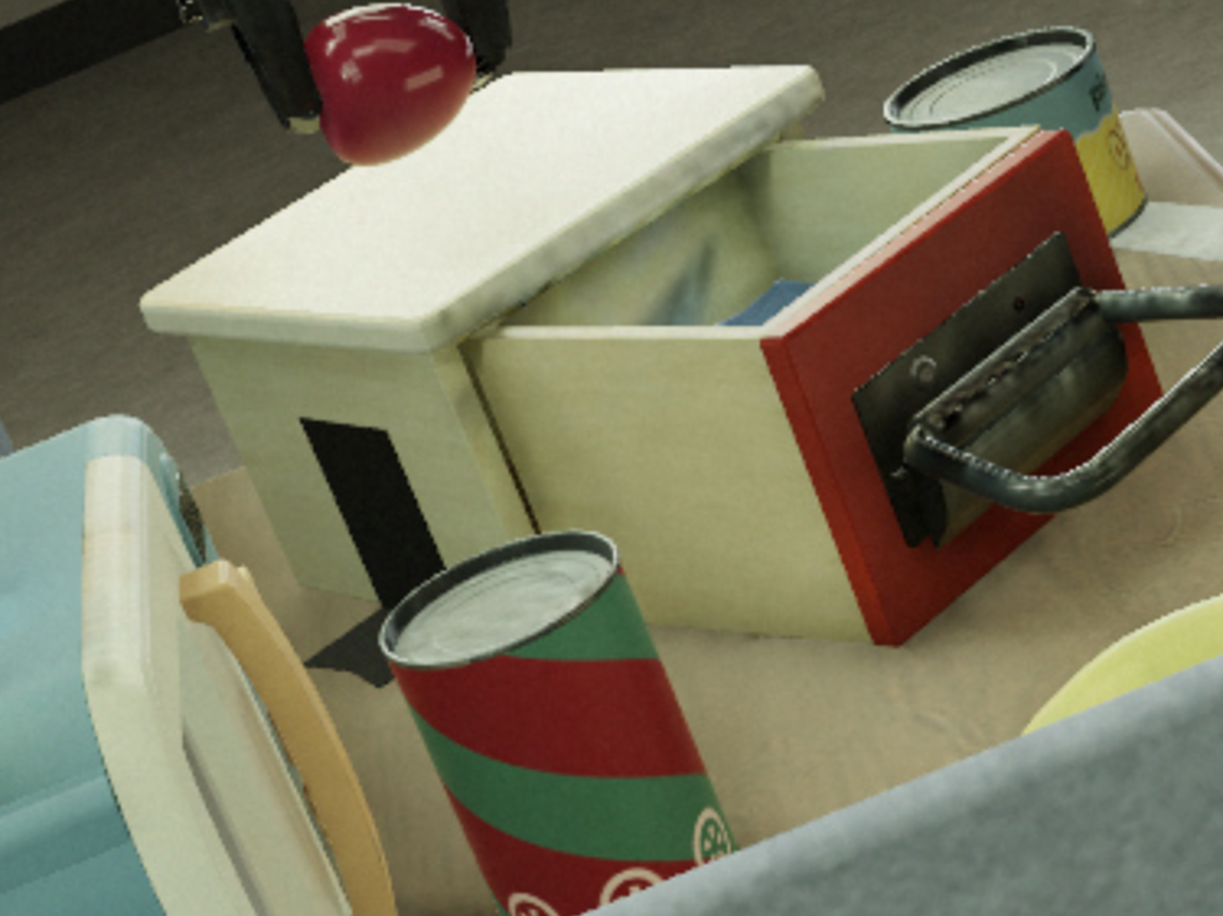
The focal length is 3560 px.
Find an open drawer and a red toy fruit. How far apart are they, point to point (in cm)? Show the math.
Open drawer: at (947, 252), depth ≈ 87.0 cm
Red toy fruit: at (392, 53), depth ≈ 93.1 cm
Gap in the image plane ≈ 14.4 cm
Depth gap = 93.1 − 87.0 = 6.1 cm
Total distance = √(gap in the image plane² + depth gap²) = √(14.4² + 6.1²) = 15.6 cm
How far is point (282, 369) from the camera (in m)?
1.003
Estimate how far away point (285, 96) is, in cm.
94.3
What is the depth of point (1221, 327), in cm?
96.3
